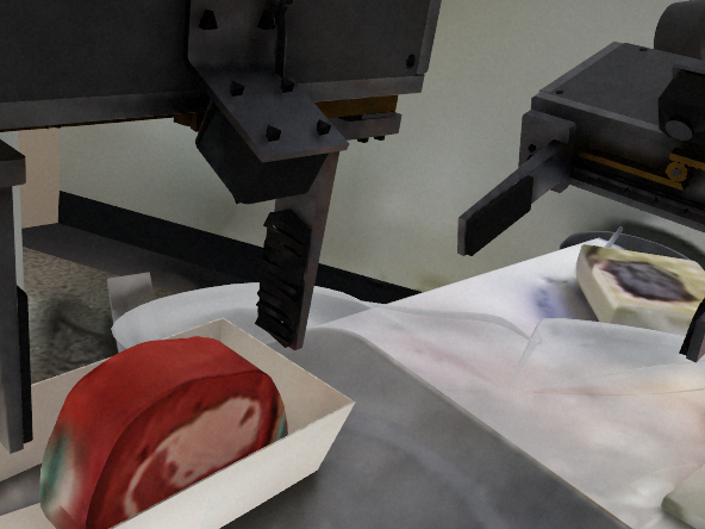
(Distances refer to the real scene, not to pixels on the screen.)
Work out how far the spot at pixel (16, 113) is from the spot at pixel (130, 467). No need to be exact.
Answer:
5 in.
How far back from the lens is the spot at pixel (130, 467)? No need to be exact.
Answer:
10 in.
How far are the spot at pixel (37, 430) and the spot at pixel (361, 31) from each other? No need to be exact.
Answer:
8 in.
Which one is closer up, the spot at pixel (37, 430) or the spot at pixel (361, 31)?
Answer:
The spot at pixel (361, 31).
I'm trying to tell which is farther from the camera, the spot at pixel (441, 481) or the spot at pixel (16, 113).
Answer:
The spot at pixel (441, 481).
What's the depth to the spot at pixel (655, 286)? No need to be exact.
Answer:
29 in.
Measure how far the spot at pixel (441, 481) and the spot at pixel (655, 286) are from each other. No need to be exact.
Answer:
19 in.
